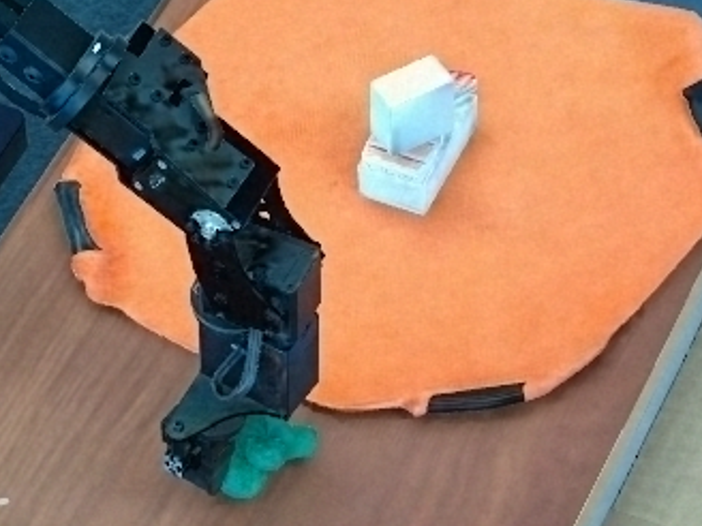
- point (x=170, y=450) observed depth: 1.5 m
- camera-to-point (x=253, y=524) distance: 1.6 m
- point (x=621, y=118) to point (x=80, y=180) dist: 0.3 m
